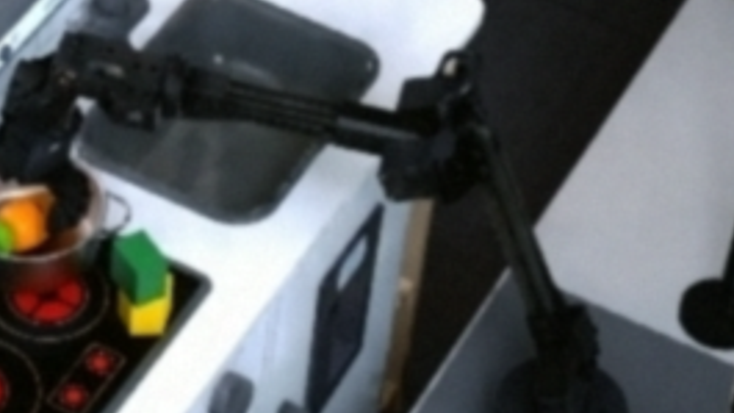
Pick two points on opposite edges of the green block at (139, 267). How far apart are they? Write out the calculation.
Physical size ≈ 5.1 cm
Edge pixels: (124, 238), (155, 299)
Size in the image = √((155 − 124)² + (299 − 238)²) = 68 px
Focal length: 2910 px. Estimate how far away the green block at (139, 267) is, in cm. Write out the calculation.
Depth = focal length × physical size ÷ size in the image = 2910 × 5.1 ÷ 68 = 218.2 cm
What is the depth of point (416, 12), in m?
2.47
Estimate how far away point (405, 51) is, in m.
2.44
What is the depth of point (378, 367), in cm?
267.5
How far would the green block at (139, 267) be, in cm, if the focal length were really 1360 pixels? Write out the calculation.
Depth = focal length × physical size ÷ size in the image = 1360 × 5.1 ÷ 68 = 102.0 cm
